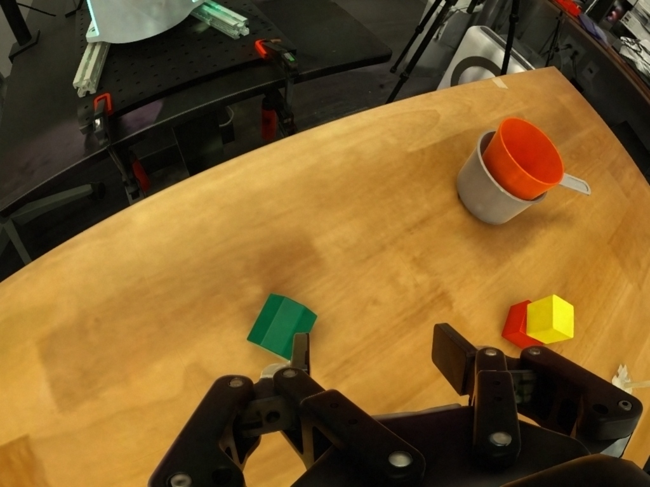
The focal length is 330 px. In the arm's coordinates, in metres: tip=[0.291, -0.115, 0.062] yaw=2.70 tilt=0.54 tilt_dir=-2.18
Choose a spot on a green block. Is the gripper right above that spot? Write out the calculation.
Green block: pixel (291, 312)
Going straight down, the gripper lands at: (338, 354)
Gap right in the picture ≈ -0.038 m
Gap up in the picture ≈ 0.026 m
Picture right, in the arm's axes = (cos(yaw), sin(yaw)) = (cos(2.70), sin(2.70)) = (-0.904, 0.427)
Picture up, in the arm's axes = (-sin(yaw), cos(yaw)) = (-0.427, -0.904)
Move = gap right × picture right + gap up × picture up = -0.038 × (-0.904, 0.427) + 0.026 × (-0.427, -0.904) = (0.023, -0.040) m
Target = tip + move = (0.291, -0.115) + (0.023, -0.040) = (0.314, -0.155) m
Length of the move = √(0.023² + (-0.040)²) = 0.046 m
Lined up (within 0.02 m)? 0.046 ≥ 0.02, so no
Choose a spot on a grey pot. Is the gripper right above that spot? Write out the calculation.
Grey pot: pixel (483, 207)
Going straight down, the gripper lands at: (338, 354)
Gap right in the picture ≈ 0.147 m
Gap up in the picture ≈ 0.122 m
Picture right, in the arm's axes = (cos(yaw), sin(yaw)) = (cos(2.70), sin(2.70)) = (-0.904, 0.427)
Picture up, in the arm's axes = (-sin(yaw), cos(yaw)) = (-0.427, -0.904)
Move = gap right × picture right + gap up × picture up = 0.147 × (-0.904, 0.427) + 0.122 × (-0.427, -0.904) = (-0.185, -0.048) m
Target = tip + move = (0.291, -0.115) + (-0.185, -0.048) = (0.106, -0.163) m
Length of the move = √((-0.185)² + (-0.048)²) = 0.191 m
Lined up (within 0.02 m)? 0.191 ≥ 0.02, so no
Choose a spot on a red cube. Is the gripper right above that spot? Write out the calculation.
Red cube: pixel (513, 333)
Going straight down, the gripper lands at: (338, 354)
Gap right in the picture ≈ 0.155 m
Gap up in the picture ≈ 0.000 m
Picture right, in the arm's axes = (cos(yaw), sin(yaw)) = (cos(2.70), sin(2.70)) = (-0.904, 0.427)
Picture up, in the arm's axes = (-sin(yaw), cos(yaw)) = (-0.427, -0.904)
Move = gap right × picture right + gap up × picture up = 0.155 × (-0.904, 0.427) + 0.000 × (-0.427, -0.904) = (-0.140, 0.066) m
Target = tip + move = (0.291, -0.115) + (-0.140, 0.066) = (0.151, -0.049) m
Length of the move = √((-0.140)² + 0.066²) = 0.155 m
Lined up (within 0.02 m)? 0.155 ≥ 0.02, so no
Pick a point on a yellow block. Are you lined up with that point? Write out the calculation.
Yellow block: pixel (557, 320)
Going straight down, the gripper lands at: (338, 354)
Gap right in the picture ≈ 0.168 m
Gap up in the picture ≈ 0.001 m
Picture right, in the arm's axes = (cos(yaw), sin(yaw)) = (cos(2.70), sin(2.70)) = (-0.904, 0.427)
Picture up, in the arm's axes = (-sin(yaw), cos(yaw)) = (-0.427, -0.904)
Move = gap right × picture right + gap up × picture up = 0.168 × (-0.904, 0.427) + 0.001 × (-0.427, -0.904) = (-0.152, 0.071) m
Target = tip + move = (0.291, -0.115) + (-0.152, 0.071) = (0.139, -0.044) m
Length of the move = √((-0.152)² + 0.071²) = 0.168 m
Lined up (within 0.02 m)? 0.168 ≥ 0.02, so no
